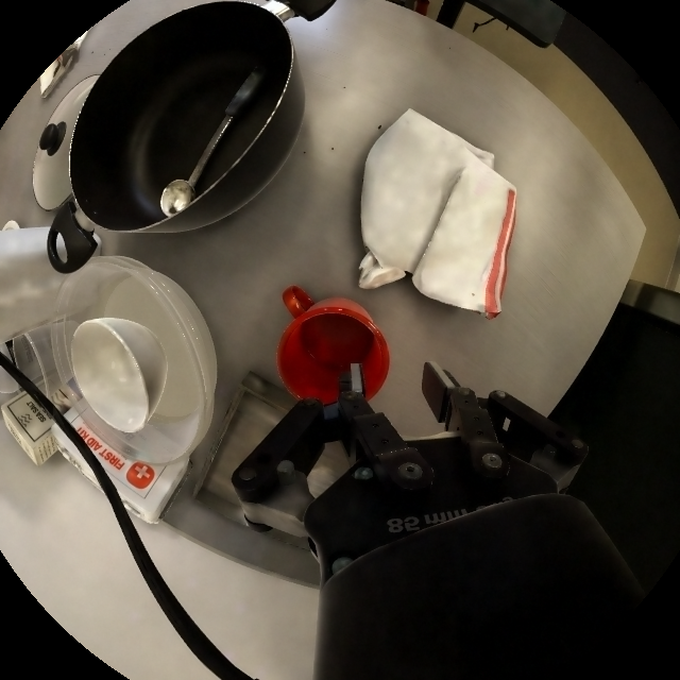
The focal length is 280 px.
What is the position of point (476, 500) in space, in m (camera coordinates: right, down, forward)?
(0.040, 0.047, 0.064)

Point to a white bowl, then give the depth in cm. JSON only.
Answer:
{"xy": [114, 358], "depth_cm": 26.9}

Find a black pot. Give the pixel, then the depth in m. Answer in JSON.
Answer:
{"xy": [124, 151], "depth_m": 0.207}

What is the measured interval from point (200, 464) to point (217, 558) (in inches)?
6.20

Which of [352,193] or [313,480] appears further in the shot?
[313,480]

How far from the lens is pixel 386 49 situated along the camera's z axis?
18.5cm

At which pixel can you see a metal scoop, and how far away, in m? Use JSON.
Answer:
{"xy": [179, 191], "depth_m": 0.237}

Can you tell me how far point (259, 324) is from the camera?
0.294 metres

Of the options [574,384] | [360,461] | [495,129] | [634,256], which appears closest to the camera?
[360,461]

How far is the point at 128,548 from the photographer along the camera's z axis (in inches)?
8.81

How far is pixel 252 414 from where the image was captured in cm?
32.5

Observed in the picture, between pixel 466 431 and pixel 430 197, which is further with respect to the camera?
pixel 430 197

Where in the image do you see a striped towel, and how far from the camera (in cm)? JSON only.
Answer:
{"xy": [446, 202], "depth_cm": 22.4}

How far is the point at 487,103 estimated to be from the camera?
201 mm

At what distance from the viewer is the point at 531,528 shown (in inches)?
1.14

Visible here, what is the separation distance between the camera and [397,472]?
0.068 meters

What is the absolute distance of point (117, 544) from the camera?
8.56 inches

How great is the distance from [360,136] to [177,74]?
252 mm

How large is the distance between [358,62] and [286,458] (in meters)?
0.367

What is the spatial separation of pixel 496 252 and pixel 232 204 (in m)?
0.251

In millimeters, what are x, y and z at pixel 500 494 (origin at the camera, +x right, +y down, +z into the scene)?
(49, 47, 64)
